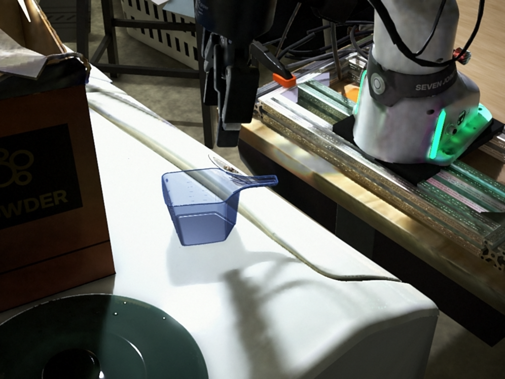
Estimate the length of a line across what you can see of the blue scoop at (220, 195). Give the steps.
Physical span ≈ 8.3 cm
Edge pixels: (218, 167), (225, 240)
Span in pixels = sqrt((225 - 218)^2 + (240 - 167)^2) = 73 px
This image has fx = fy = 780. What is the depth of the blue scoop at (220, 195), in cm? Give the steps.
Distance from the camera = focal length * physical span / span in pixels = 780 * 8.3 / 73 = 88.7 cm
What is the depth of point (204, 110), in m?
2.521
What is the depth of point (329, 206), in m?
1.290
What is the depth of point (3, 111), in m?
0.681
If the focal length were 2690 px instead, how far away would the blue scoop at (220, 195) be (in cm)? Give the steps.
Distance from the camera = focal length * physical span / span in pixels = 2690 * 8.3 / 73 = 305.8 cm
